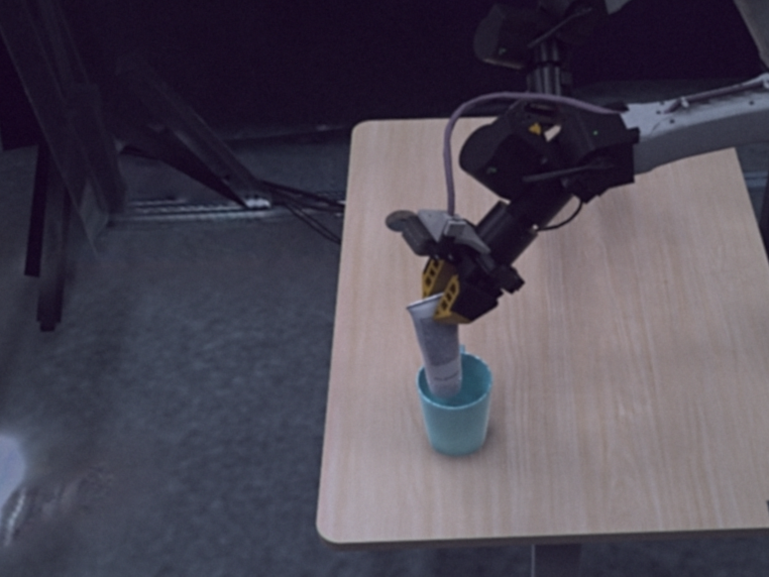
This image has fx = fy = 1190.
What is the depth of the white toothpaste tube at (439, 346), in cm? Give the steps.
Actual size ≈ 4.5 cm
Edges: (421, 352), (459, 341)
Apparent size = √((459 - 421)² + (352 - 341)²) = 40 px
Depth = focal length × actual size / apparent size = 1190 × 4.5 / 40 = 133.9 cm
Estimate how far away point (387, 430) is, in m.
1.468
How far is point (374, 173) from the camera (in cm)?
183.9
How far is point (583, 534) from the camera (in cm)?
135.7
